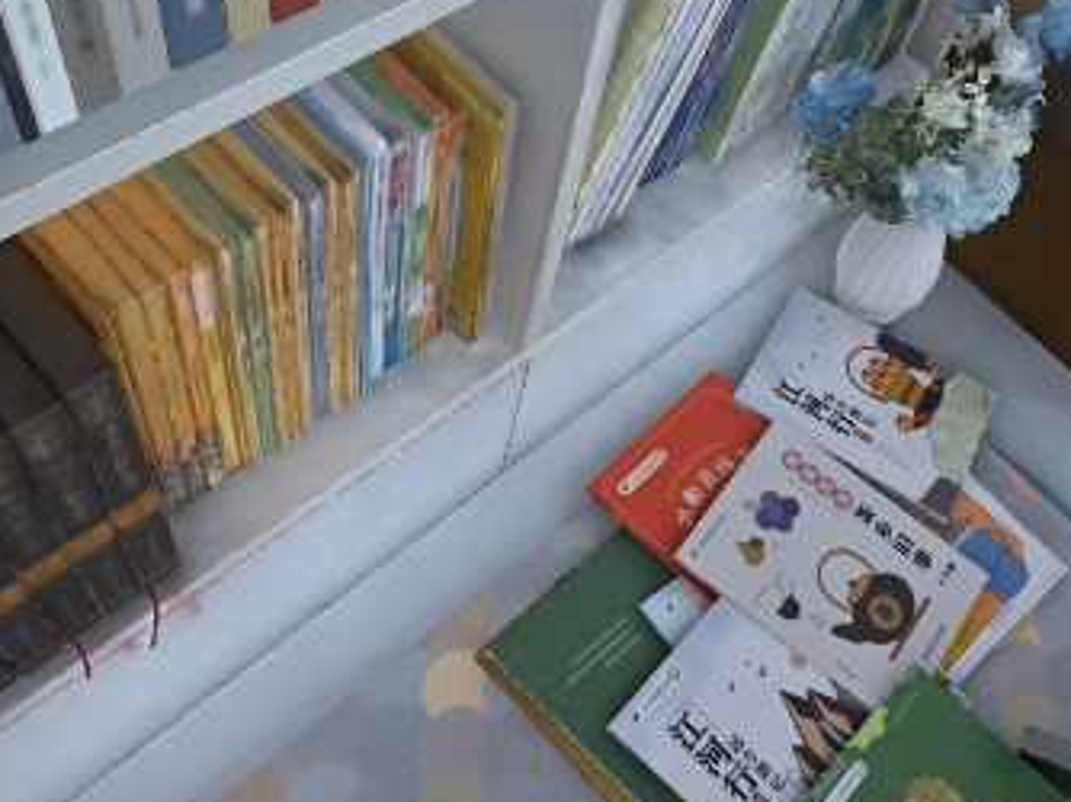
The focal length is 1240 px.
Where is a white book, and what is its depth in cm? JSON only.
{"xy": [755, 550], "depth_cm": 99.6}
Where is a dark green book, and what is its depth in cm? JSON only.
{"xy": [604, 656], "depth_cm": 95.6}
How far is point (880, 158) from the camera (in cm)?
97.9
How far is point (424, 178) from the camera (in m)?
0.700
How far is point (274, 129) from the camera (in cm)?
64.5
